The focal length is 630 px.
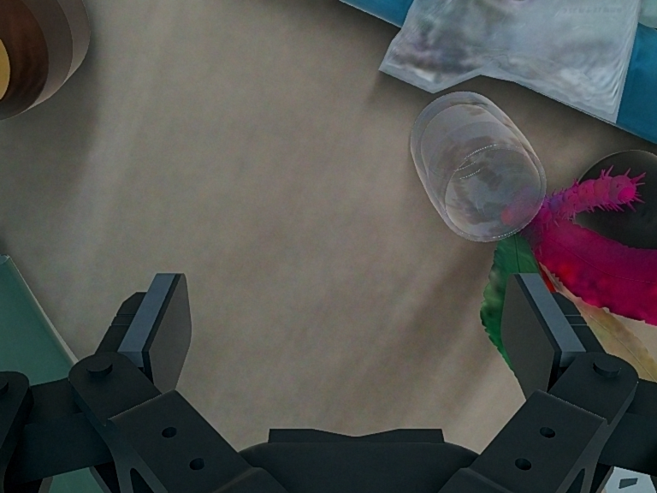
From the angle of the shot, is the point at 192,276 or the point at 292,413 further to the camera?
the point at 292,413

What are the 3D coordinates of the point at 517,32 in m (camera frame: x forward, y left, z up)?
(0.258, -0.077, 0.087)

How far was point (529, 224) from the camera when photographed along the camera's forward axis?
32.7 cm

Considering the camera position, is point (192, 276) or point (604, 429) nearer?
point (604, 429)

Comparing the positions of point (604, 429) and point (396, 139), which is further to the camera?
point (396, 139)

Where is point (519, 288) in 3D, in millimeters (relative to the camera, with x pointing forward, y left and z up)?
(158, -48, -11)

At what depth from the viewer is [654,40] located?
11.34 inches

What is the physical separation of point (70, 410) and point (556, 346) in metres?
0.10

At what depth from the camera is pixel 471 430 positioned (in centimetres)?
45.8

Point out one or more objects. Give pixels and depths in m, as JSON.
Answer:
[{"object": "clear glass", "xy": [457, 161], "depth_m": 0.275}]

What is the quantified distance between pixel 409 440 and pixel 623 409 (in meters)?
0.04

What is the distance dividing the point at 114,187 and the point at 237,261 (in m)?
0.08

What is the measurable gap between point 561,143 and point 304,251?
156 mm

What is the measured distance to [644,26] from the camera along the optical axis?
11.47 inches

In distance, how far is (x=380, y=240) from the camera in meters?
0.37

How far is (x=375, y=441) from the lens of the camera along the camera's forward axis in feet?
0.36

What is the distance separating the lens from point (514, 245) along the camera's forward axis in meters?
0.31

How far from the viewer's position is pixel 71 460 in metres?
0.13
